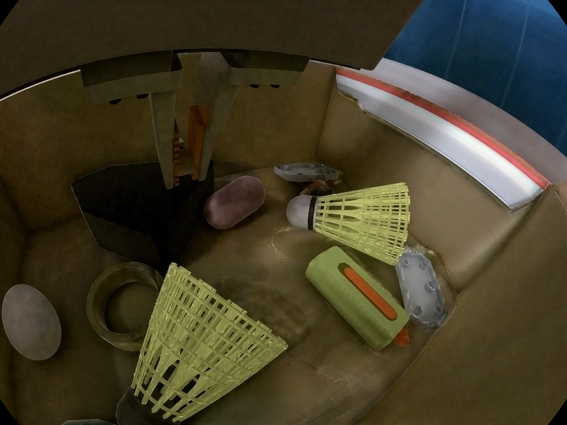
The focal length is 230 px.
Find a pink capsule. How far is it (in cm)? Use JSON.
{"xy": [252, 190], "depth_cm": 16.7}
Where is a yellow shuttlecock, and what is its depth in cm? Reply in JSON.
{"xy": [194, 361], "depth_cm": 6.0}
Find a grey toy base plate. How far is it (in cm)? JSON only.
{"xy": [410, 268], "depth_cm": 16.2}
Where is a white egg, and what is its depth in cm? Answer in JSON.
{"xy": [50, 333], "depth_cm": 6.3}
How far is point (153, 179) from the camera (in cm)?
13.8
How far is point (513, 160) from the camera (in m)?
0.095
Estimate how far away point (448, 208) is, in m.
0.148
